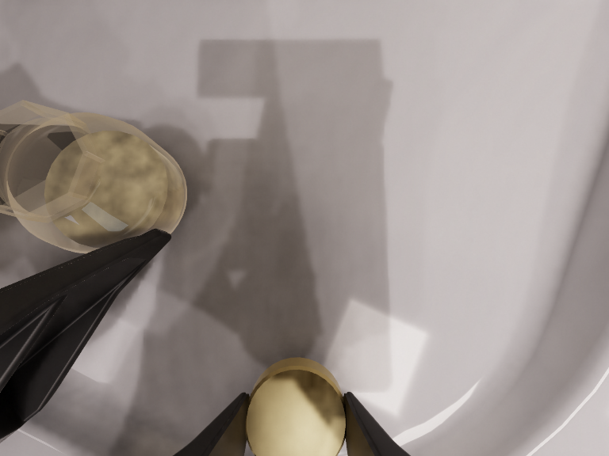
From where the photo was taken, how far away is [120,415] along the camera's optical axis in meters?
0.125

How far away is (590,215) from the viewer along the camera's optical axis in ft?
0.423

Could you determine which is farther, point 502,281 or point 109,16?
point 109,16

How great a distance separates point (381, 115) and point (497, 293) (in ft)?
0.346

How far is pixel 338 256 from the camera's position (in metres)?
0.135

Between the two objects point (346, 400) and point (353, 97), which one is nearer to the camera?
point (346, 400)

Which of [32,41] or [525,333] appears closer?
[525,333]

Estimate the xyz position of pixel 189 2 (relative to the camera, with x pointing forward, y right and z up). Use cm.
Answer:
(15.4, -6.5, 12.7)

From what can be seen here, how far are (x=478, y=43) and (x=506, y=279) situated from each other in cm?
12.6

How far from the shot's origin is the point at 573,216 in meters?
0.133

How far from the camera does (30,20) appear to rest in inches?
6.06

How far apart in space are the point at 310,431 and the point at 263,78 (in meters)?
0.162

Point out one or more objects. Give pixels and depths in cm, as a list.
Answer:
- bottle [94,176]: 7.4 cm

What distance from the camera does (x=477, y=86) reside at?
0.145m

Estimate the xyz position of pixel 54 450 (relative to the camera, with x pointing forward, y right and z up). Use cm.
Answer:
(11.3, -10.3, -9.1)

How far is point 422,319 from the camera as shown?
130 mm

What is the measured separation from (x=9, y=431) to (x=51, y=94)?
156 mm

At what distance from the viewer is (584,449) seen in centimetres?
10.6
